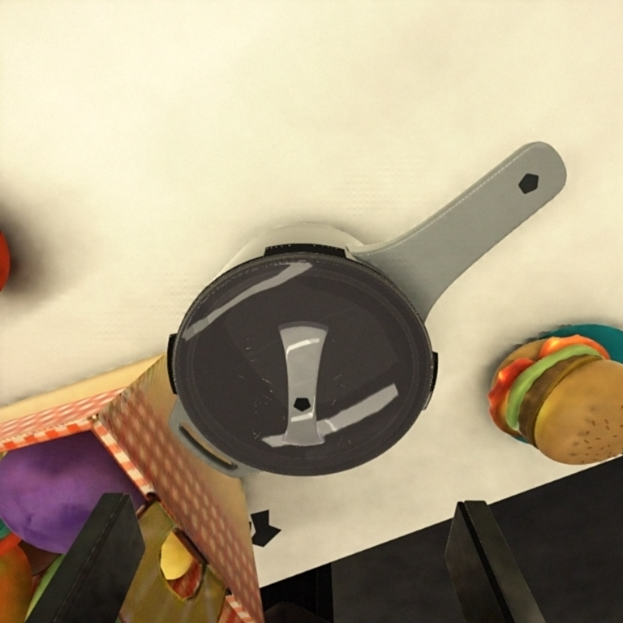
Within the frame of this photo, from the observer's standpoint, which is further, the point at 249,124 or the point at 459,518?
the point at 249,124

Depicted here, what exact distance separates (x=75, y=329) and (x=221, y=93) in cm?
17.7

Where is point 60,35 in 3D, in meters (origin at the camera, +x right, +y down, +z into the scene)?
(-0.123, -0.135, 0.179)

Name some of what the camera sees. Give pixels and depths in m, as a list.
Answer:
- dark saucepan lid (328, 367): 0.145 m
- toy burger (557, 380): 0.203 m

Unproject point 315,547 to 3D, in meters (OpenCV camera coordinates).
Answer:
(0.004, 0.217, 0.335)

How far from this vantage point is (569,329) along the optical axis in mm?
236

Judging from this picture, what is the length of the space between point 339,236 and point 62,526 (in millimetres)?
183

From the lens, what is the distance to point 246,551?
246 mm

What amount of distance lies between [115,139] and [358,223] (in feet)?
0.464

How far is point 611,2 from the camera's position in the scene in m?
0.173

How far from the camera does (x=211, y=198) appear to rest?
0.210m

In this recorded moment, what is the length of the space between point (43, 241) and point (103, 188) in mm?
53

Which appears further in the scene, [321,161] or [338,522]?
[338,522]

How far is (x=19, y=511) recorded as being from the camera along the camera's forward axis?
0.163 m

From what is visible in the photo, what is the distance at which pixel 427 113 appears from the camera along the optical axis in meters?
0.192

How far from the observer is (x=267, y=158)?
0.661 ft

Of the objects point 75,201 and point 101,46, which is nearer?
point 101,46

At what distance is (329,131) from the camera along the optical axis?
196 millimetres
